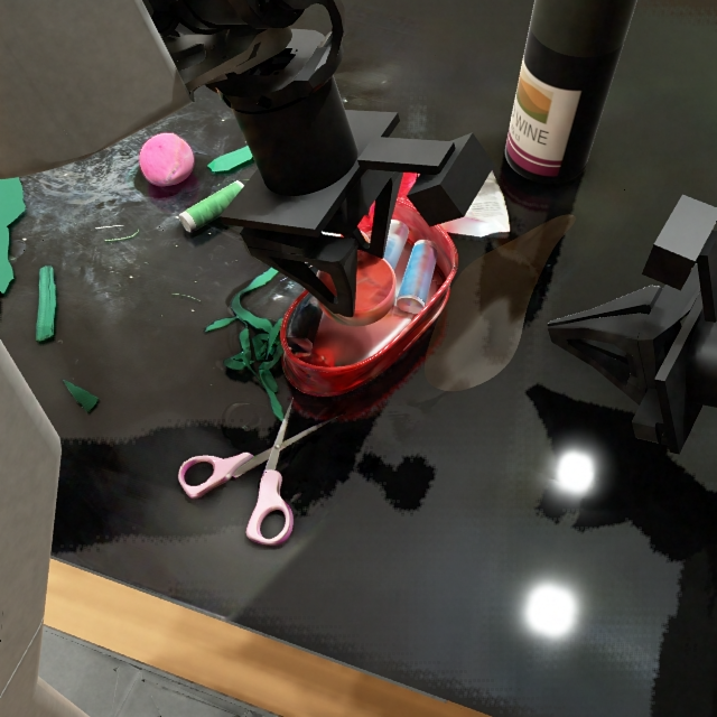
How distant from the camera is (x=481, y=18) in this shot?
0.822 metres

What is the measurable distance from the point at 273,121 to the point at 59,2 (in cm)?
11.5

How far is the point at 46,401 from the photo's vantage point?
579mm

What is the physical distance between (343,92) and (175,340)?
297 millimetres

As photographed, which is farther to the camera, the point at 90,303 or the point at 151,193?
the point at 151,193

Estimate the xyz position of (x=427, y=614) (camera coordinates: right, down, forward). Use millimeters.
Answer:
(41, 152, 500)

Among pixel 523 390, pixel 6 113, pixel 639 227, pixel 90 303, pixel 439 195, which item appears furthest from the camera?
pixel 639 227

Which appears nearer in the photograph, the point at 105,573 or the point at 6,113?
the point at 6,113

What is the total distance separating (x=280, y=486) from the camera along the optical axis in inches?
21.46

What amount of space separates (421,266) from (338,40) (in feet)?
0.735

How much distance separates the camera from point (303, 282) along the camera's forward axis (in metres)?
0.520

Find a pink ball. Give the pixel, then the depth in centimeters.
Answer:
[175, 155], 67.0 centimeters

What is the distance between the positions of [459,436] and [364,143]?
205 millimetres

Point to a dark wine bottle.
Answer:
[574,109]

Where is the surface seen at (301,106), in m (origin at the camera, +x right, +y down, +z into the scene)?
(-0.029, -0.128, 0.428)

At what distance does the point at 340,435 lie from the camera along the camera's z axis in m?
0.566

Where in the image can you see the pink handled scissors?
(271,496)

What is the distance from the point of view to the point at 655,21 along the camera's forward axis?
32.32 inches

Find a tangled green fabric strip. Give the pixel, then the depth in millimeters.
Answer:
[257,338], 606 millimeters

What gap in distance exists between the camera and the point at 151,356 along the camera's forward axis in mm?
600

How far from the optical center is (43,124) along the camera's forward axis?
0.390m
